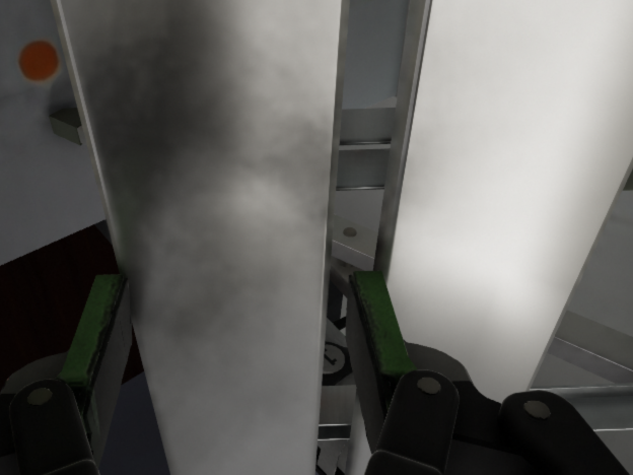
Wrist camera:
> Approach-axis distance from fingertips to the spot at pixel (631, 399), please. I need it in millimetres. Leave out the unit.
34
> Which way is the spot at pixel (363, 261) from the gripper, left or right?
right
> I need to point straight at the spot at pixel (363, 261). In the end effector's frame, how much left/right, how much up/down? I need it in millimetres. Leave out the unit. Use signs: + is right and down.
64, 74
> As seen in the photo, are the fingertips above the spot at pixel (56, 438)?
yes
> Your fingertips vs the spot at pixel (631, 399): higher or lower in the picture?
higher
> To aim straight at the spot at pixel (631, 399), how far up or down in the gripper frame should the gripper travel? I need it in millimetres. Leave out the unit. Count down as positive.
79
